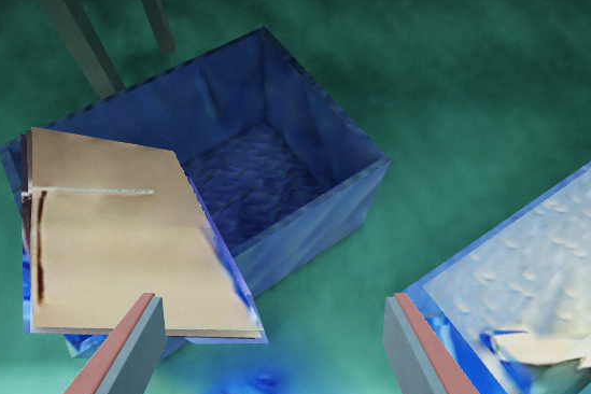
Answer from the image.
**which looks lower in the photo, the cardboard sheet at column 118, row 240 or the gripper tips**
The gripper tips.

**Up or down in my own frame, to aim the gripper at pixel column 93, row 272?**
down

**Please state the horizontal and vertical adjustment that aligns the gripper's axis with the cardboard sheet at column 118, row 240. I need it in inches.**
6.5 to the left, then 3.0 down

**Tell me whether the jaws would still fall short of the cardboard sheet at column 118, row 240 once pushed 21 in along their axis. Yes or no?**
No.

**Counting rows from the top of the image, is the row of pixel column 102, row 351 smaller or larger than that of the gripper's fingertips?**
Larger.

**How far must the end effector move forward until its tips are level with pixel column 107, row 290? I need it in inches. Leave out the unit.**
7.8

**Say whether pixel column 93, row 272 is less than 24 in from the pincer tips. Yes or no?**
Yes.

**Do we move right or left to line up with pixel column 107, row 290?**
left

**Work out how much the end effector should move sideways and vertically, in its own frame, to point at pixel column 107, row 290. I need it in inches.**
6.6 to the left, then 4.5 down

